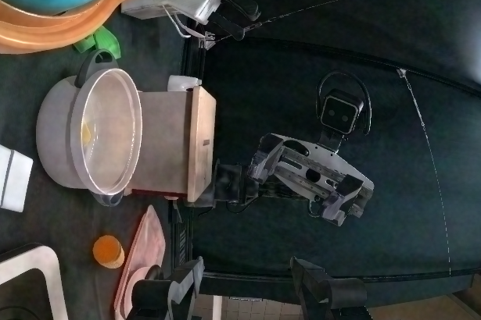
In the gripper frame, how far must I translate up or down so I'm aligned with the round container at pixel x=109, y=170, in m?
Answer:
up 0.065
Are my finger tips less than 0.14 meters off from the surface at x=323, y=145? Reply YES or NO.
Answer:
NO
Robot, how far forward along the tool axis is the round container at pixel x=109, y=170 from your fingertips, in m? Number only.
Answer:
0.076
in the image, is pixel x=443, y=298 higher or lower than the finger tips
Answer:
lower
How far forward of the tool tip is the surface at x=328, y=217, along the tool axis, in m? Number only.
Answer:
0.032
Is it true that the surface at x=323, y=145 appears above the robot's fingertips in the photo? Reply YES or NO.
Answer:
YES
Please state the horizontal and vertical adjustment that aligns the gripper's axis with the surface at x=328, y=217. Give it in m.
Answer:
right 0.072, up 0.028
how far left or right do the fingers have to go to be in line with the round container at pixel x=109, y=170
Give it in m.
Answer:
left 0.142
